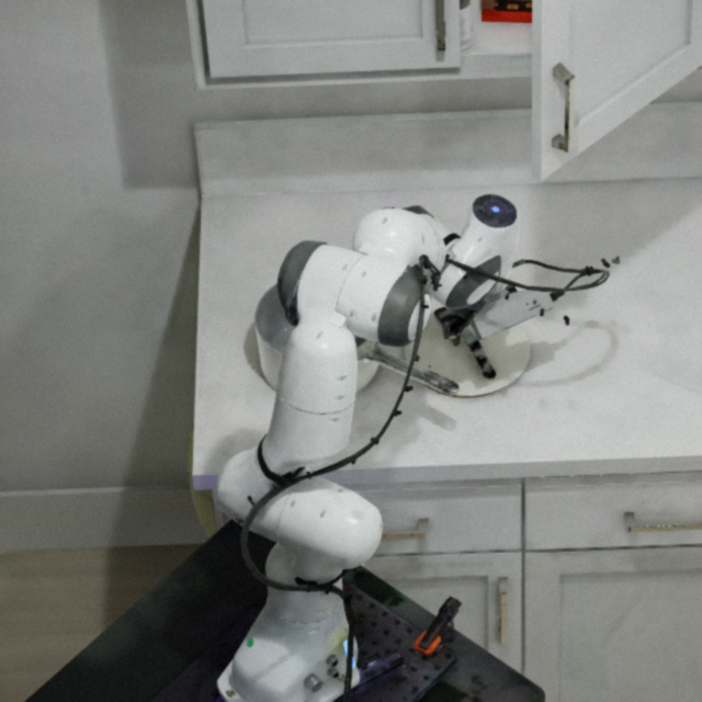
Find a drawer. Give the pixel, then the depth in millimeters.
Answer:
[636, 497], 4455 millimeters

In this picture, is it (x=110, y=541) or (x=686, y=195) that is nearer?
(x=686, y=195)

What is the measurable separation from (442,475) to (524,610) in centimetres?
39.4

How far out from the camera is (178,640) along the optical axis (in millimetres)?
4266

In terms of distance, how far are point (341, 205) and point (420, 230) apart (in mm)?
897

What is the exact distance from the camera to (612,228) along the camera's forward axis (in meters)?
4.722

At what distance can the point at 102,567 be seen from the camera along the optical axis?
17.975 feet

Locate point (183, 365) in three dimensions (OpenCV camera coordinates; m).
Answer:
(-0.309, 0.027, 5.158)

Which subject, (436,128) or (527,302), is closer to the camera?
(527,302)

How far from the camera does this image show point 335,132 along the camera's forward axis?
4.718 metres

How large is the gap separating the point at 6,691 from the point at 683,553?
1430 millimetres

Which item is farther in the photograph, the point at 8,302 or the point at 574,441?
the point at 8,302

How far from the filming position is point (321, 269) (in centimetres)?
382.3

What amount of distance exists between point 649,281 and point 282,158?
661mm

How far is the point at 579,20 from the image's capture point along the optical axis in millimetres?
3903

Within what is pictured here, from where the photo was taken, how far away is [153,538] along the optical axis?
18.019 ft

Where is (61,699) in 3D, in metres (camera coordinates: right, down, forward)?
(-0.435, 0.524, 4.199)

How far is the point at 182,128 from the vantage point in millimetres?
4735
